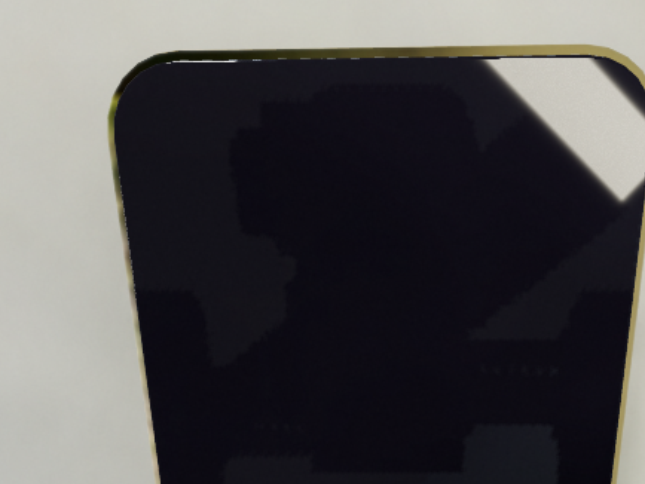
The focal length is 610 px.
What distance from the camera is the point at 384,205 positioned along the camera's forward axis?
0.286 feet

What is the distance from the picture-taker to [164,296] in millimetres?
92

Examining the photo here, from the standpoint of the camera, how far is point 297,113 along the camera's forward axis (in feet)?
0.286

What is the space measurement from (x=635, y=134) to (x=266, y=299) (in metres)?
0.055

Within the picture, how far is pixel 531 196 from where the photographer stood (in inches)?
3.33

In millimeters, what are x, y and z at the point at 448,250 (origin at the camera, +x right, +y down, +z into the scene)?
(18, 1, 87)

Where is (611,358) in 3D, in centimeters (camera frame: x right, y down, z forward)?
(4.3, 1.7, 8.5)

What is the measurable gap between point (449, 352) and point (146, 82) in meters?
0.055

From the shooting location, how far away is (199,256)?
91 millimetres

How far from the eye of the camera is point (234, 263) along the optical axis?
0.297 ft

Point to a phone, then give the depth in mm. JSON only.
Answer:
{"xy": [326, 309], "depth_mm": 90}

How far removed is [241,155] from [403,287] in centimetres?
2.8

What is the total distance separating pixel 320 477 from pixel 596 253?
0.054 m

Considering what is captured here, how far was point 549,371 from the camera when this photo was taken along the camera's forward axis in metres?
0.087

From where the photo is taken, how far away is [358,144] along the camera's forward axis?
8.7 centimetres
